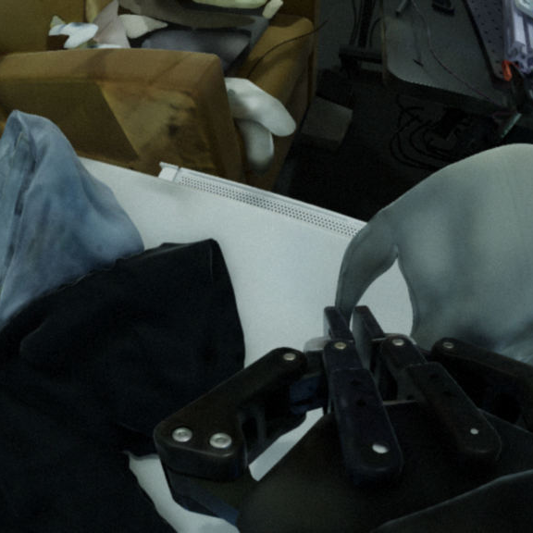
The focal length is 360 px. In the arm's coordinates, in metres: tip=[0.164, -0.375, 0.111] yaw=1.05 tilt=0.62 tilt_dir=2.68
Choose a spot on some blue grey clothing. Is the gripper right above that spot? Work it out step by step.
Blue grey clothing: at (46, 213)
Where the gripper would land: (328, 345)
Gap right in the picture ≈ -0.177 m
Gap up in the picture ≈ 0.071 m
Picture right, in the arm's axes = (cos(yaw), sin(yaw)) = (cos(1.05), sin(1.05)) = (0.498, 0.867)
Picture up, in the arm's axes = (-sin(yaw), cos(yaw)) = (-0.867, 0.498)
Move = gap right × picture right + gap up × picture up = -0.177 × (0.498, 0.867) + 0.071 × (-0.867, 0.498) = (-0.150, -0.118) m
Goal = tip + move = (0.164, -0.375) + (-0.150, -0.118) = (0.014, -0.493) m
Distance to move = √((-0.150)² + (-0.118)²) = 0.191 m
Lined up (within 0.02 m)? 0.191 ≥ 0.02, so no
